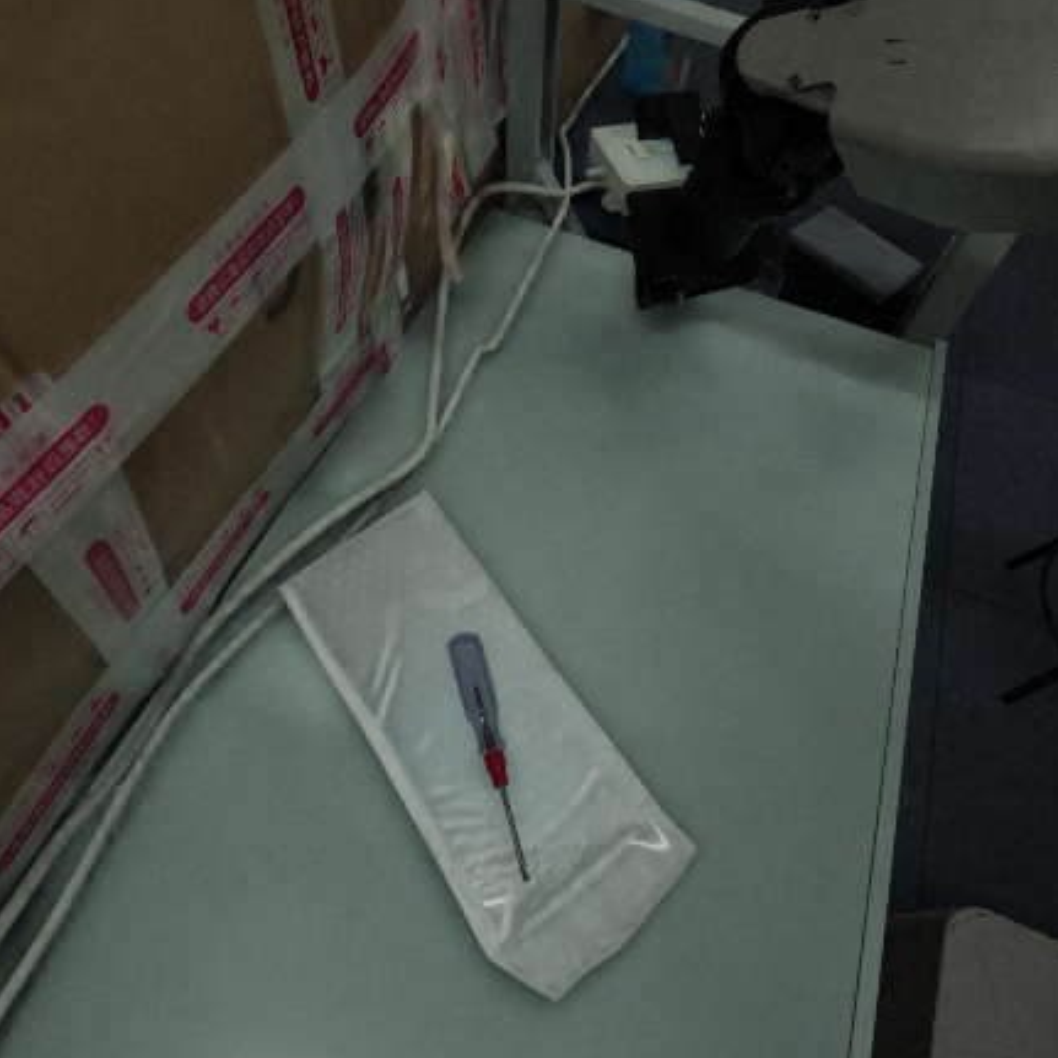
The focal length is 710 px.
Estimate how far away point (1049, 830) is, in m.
1.19
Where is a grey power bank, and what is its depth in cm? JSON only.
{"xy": [860, 251], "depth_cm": 64.0}
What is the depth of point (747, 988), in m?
0.35
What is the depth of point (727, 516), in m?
0.49
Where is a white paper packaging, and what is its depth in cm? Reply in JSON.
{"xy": [587, 855], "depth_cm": 36.5}
